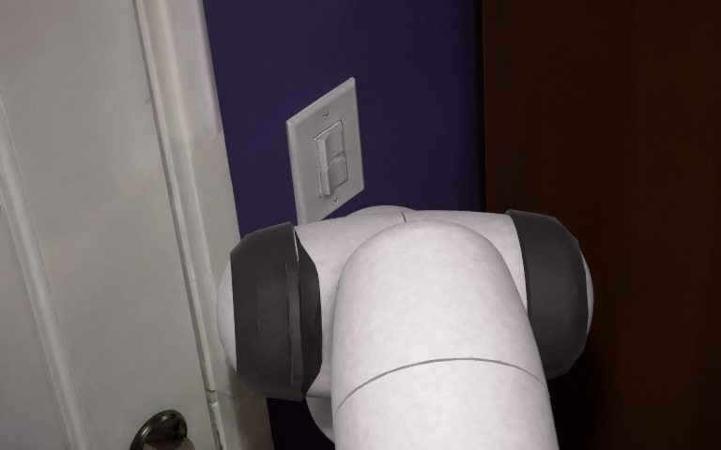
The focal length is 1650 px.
Q: Determine whether pixel (x=23, y=201) is positioned at a distance of less than 60 centimetres from the camera. (Y/N)
A: N
Q: quick check: the light switch @ (x=305, y=132) or pixel (x=377, y=263) closer to cam?
A: pixel (x=377, y=263)
Q: Give me the depth of pixel (x=375, y=82). (Unit: centimeters) Just the number.
A: 143
Q: how far is it pixel (x=145, y=138) to the light switch @ (x=305, y=132)
(Unit: centimeters) Just the number.
A: 18
Q: how far away is pixel (x=377, y=263) from pixel (x=636, y=317)
(Unit: centimeters) Just the number.
A: 75
Q: Tell me if pixel (x=145, y=138) is beyond 50 centimetres from the camera. (Y/N)
A: Y
Q: Tell me which of pixel (x=517, y=274) and pixel (x=396, y=442) sits nearer to the lens.
A: pixel (x=396, y=442)
